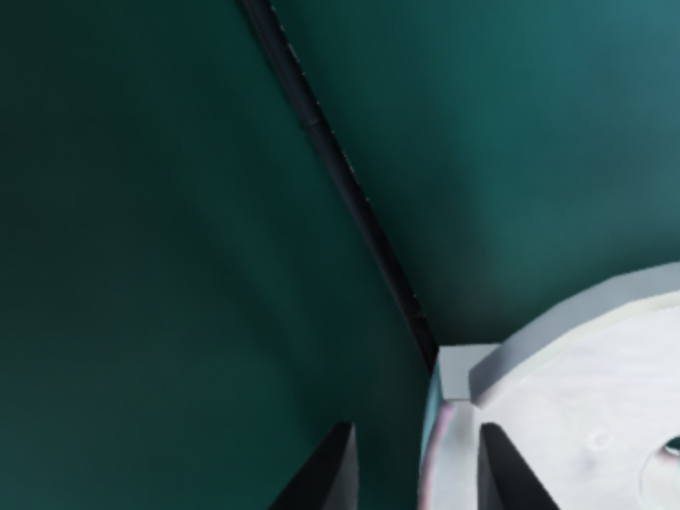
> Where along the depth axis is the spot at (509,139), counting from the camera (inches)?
4 inches
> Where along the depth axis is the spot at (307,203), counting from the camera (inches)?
5 inches
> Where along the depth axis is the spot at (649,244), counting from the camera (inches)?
4 inches
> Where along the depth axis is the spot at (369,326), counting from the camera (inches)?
5 inches
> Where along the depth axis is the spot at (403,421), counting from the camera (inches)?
5 inches
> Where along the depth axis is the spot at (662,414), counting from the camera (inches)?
4 inches
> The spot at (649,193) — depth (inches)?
4 inches
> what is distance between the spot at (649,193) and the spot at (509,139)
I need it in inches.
1 inch
